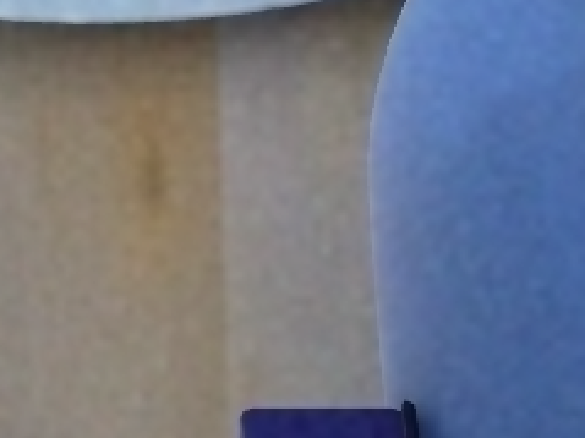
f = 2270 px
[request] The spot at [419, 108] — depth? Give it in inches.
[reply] The depth is 7.3 inches.
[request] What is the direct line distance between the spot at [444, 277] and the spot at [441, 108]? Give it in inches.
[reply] roughly 0.9 inches
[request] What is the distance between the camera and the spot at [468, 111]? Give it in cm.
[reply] Maybe 17.2 centimeters.
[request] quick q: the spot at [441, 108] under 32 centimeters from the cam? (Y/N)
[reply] Y
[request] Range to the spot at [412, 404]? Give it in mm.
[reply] Looks like 157 millimeters.
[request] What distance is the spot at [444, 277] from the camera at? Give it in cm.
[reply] That's 16.0 centimeters.
